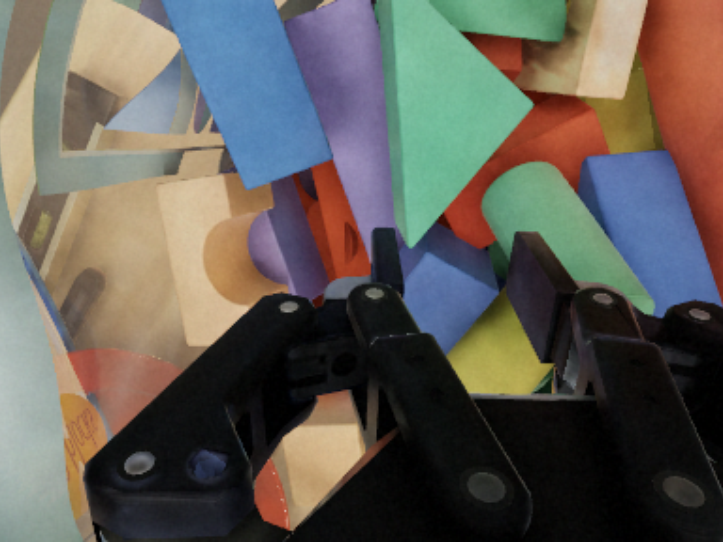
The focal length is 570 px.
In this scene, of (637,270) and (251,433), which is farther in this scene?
(637,270)

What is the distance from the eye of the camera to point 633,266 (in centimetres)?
22.5

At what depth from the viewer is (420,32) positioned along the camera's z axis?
204 millimetres

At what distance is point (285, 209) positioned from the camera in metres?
0.288

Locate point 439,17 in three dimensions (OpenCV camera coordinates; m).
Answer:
(0.028, -0.090, 0.202)

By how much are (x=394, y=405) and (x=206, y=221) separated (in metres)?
0.173

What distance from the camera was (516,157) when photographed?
0.247 m

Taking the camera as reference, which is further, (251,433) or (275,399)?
(275,399)

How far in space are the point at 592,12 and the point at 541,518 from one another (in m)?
0.205

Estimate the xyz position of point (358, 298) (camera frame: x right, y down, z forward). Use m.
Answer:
(-0.001, 0.006, 0.121)

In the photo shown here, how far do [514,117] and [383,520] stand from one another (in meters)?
0.179

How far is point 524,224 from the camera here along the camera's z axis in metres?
0.223

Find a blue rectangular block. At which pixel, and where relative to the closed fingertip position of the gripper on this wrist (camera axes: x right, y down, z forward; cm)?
(266,113), offset (-6.2, -5.3, 3.6)

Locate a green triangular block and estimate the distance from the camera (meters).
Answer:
(447, 76), 0.210 meters

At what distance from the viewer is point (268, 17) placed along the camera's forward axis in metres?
0.195

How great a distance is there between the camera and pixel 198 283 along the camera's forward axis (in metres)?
0.251

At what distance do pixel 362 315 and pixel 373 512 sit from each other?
4.5 cm

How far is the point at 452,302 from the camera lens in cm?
24.5

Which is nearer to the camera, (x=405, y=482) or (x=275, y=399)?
(x=405, y=482)
